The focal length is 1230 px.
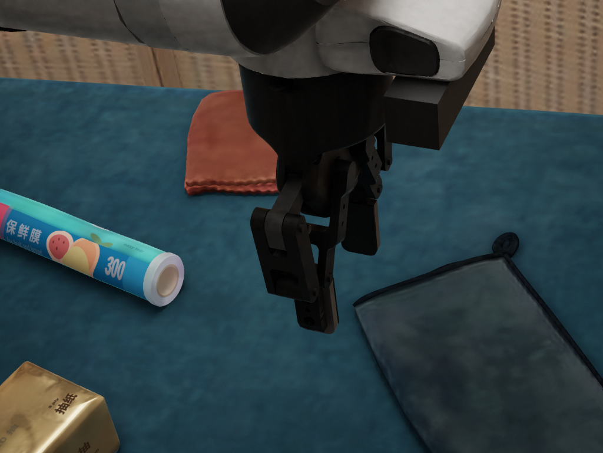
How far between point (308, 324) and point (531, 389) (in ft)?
1.267

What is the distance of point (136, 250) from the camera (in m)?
1.136

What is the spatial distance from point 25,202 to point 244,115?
258mm

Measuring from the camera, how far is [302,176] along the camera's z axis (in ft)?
1.979

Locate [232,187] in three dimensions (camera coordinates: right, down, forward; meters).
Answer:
(-0.070, -0.039, 1.256)

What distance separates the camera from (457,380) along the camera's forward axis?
3.326 feet

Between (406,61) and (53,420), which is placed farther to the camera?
(53,420)

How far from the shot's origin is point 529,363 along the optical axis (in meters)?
1.019

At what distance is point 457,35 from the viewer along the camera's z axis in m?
0.534

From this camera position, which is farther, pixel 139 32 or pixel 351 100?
pixel 351 100

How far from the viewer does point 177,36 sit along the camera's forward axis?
455 mm

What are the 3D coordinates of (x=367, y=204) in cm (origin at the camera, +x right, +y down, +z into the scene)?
(3.7, -1.2, 69.8)

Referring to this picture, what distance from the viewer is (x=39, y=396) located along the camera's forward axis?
98.4 cm

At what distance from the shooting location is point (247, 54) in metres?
0.461

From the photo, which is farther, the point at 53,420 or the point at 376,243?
the point at 53,420

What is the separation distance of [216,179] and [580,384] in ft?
1.457

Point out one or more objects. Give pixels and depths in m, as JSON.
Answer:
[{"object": "plastic wrap roll", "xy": [65, 236], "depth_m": 1.171}]

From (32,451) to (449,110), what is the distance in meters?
0.523
